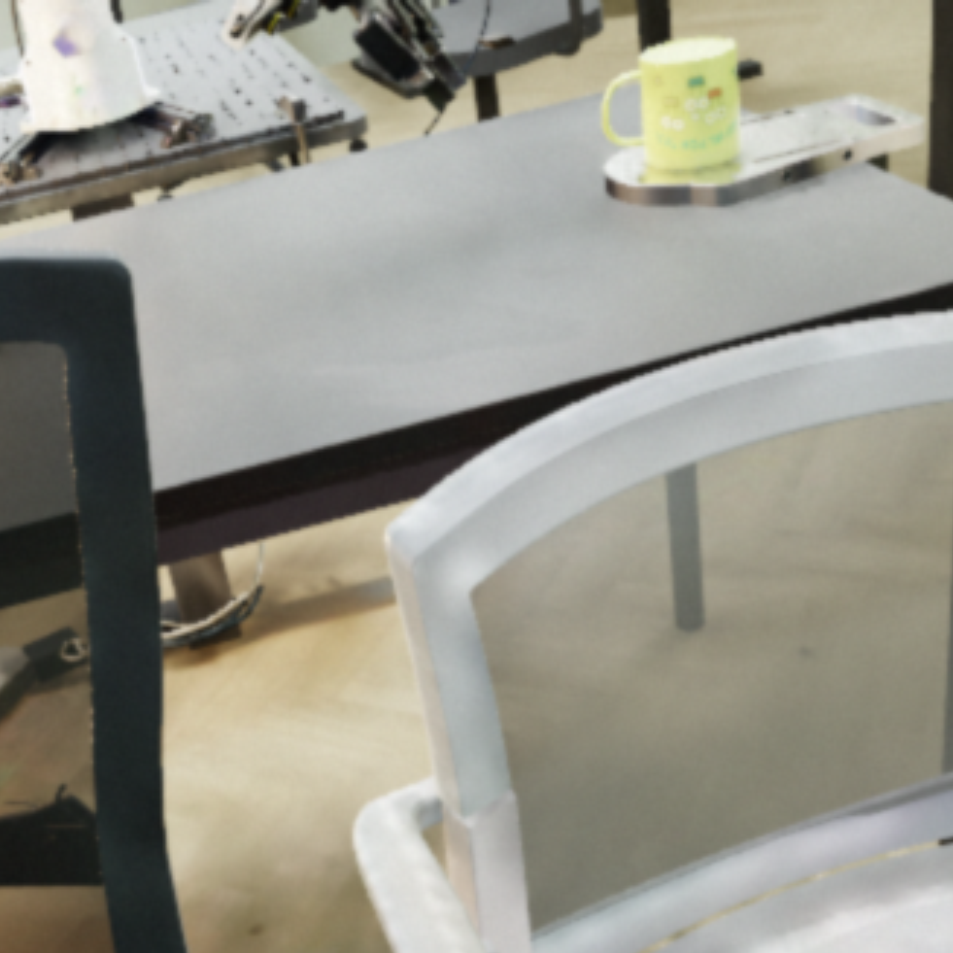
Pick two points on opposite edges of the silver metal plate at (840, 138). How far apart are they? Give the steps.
Physical span ≈ 28.8 cm
Edges: (606, 190), (923, 119)
Span in the image = √((923 − 606)² + (190 − 119)²) = 325 px
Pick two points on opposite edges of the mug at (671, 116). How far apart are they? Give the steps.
Physical span ≈ 11.7 cm
Edges: (671, 40), (671, 168)
Span in the image = 168 − 40 = 128 px
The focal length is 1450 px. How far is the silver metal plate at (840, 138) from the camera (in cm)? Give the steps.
Depth = focal length × physical span / span in the image = 1450 × 28.8 / 325 = 128.5 cm
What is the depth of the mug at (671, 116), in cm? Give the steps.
Depth = focal length × physical span / span in the image = 1450 × 11.7 / 128 = 132.5 cm
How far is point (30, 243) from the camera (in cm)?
156.7
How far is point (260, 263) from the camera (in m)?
1.37
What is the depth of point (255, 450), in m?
1.03
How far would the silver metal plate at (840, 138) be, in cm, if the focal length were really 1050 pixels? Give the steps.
Depth = focal length × physical span / span in the image = 1050 × 28.8 / 325 = 93.0 cm
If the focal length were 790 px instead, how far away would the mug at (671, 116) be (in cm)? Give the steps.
Depth = focal length × physical span / span in the image = 790 × 11.7 / 128 = 72.2 cm
